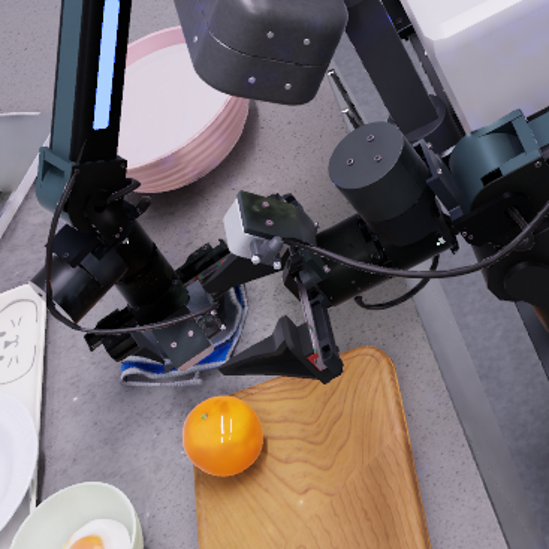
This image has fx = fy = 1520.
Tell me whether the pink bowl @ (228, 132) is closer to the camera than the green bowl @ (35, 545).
no
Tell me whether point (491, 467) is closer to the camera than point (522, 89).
no
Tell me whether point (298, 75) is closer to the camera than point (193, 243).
yes
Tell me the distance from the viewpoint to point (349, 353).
I'd say 1.50 m.
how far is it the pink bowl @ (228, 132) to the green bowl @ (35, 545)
They're about 0.51 m apart.
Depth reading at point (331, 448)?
The depth is 1.44 m.
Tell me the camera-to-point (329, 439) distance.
About 1.45 m.
